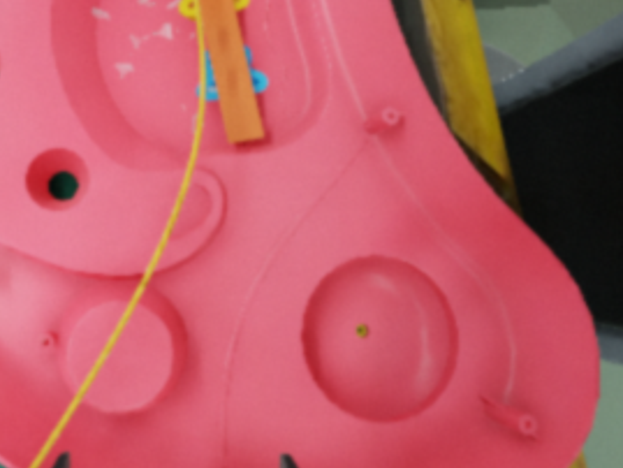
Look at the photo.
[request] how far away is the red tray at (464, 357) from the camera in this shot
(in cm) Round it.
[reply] 20 centimetres
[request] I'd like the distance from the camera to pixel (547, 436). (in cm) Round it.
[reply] 19 centimetres
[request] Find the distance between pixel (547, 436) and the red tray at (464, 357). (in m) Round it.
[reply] 0.03 metres
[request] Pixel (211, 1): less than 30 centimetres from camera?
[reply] Yes
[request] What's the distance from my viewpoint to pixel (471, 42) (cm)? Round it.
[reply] 24 centimetres
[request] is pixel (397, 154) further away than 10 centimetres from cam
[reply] Yes
